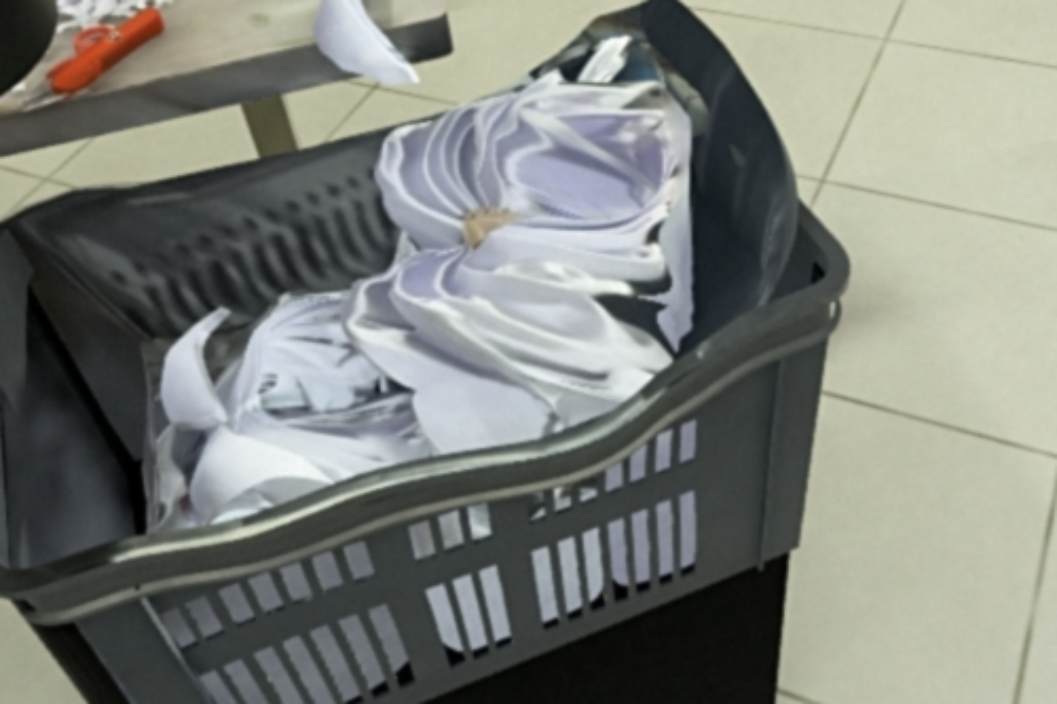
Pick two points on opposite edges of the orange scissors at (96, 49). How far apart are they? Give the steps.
Actual size: about 11.0 cm
Opposite edges: (32, 96), (154, 8)
Apparent size = sqrt((154 - 32)^2 + (96 - 8)^2) = 150 px
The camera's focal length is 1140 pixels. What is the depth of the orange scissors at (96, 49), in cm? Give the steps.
Distance = focal length * actual size / apparent size = 1140 * 11.0 / 150 = 83.6 cm
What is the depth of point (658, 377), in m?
0.69
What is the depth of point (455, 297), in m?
0.74
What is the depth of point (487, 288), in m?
0.73
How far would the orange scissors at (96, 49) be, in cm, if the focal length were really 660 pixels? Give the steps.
Distance = focal length * actual size / apparent size = 660 * 11.0 / 150 = 48.4 cm
